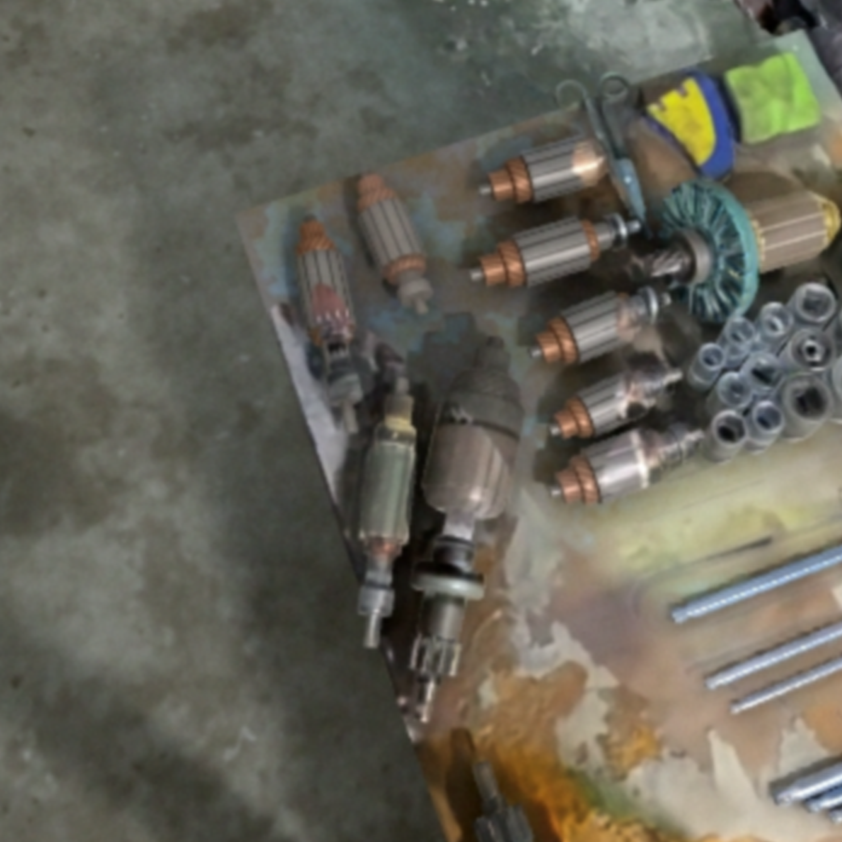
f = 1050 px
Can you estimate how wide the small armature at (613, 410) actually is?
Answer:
2.6 centimetres
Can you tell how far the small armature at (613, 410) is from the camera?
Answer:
57.8 centimetres
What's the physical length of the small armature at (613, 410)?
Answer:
8.3 centimetres
